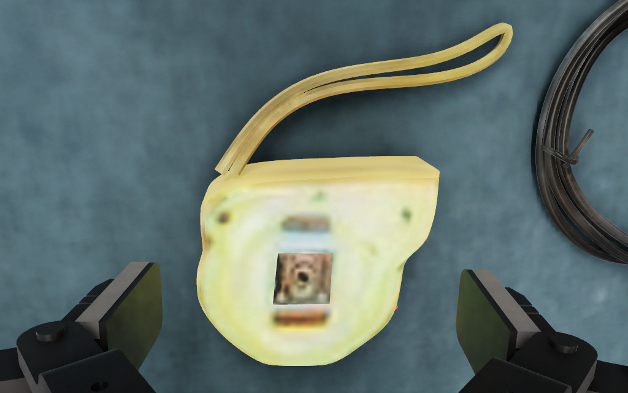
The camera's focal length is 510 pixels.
**Question:** Depth of the cable at (569,86) from the viewer?
**Answer:** around 7.4 inches

**Question:** Which is nearest the camera out of the surface at (317,126) and the yellow tape measure at (287,250)?
**Answer:** the yellow tape measure at (287,250)

**Question:** What is the depth value of the surface at (448,167)?
**Answer:** around 7.7 inches

**Question:** Along the viewing direction, how far away is the surface at (306,137)?
**Answer:** around 7.3 inches

**Question:** Depth-wise, the surface at (176,156) or the surface at (276,201): which comes first?
**Answer:** the surface at (276,201)

**Question:** Can you tell how far the surface at (40,164) is from the camera?
**Answer:** around 7.0 inches

**Question:** What's the depth of the surface at (428,255) in this frame?
**Answer:** around 8.0 inches

